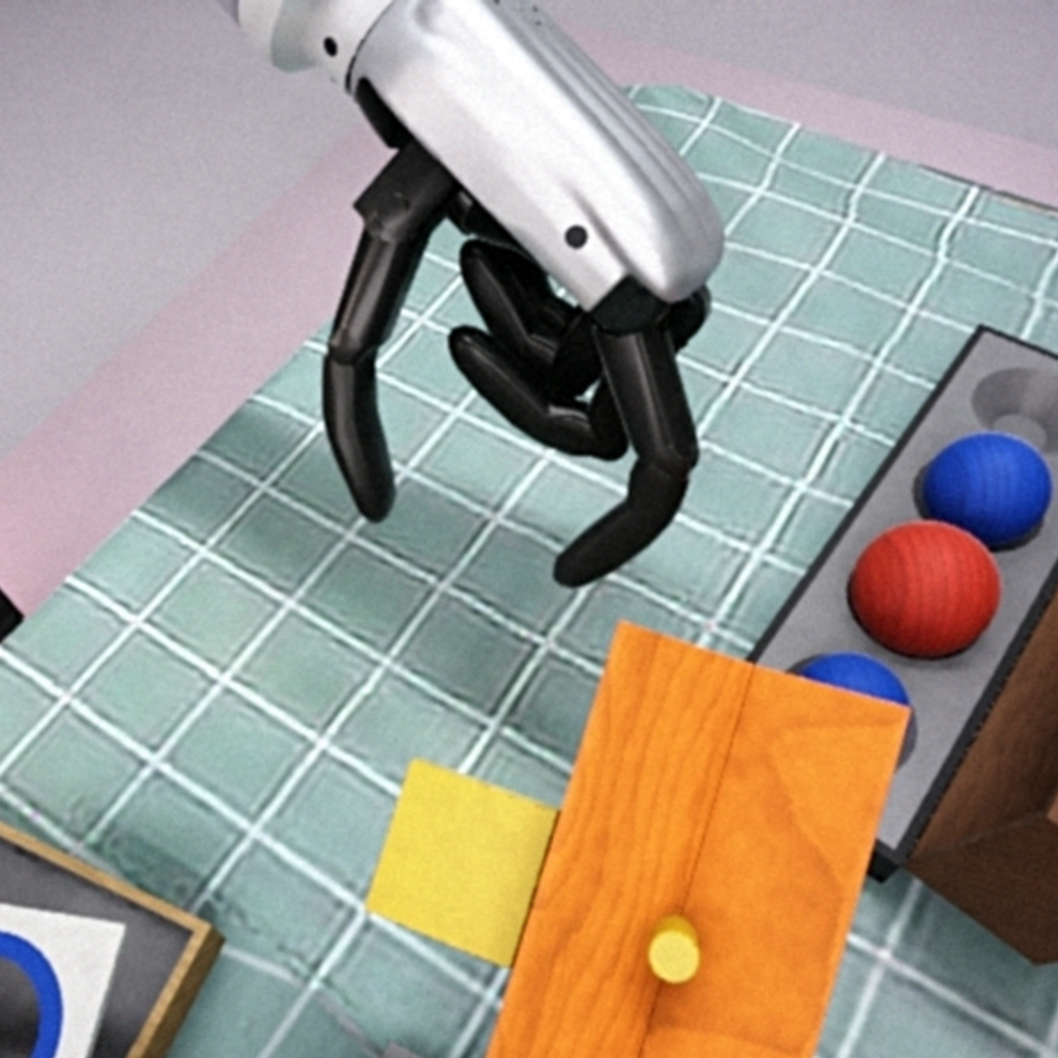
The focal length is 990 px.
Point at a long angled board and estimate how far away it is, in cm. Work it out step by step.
Position in the image: (650, 914)
Opposite edges: (392, 817), (844, 944)
Apparent size = sqrt((844 - 392)^2 + (944 - 817)^2) = 470 px
True size: about 8.7 cm
Depth = focal length * true size / apparent size = 990 * 8.7 / 470 = 18.3 cm
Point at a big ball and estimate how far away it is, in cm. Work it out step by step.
Position in the image: (942, 607)
Opposite edges: (926, 521), (926, 655)
Apparent size = 655 - 521 = 134 px
True size: about 4.5 cm
Depth = focal length * true size / apparent size = 990 * 4.5 / 134 = 33.2 cm
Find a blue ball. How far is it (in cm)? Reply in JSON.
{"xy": [997, 501], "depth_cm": 34.4}
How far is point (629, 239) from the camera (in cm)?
23.0
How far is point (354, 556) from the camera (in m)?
0.40
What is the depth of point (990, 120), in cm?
164.7
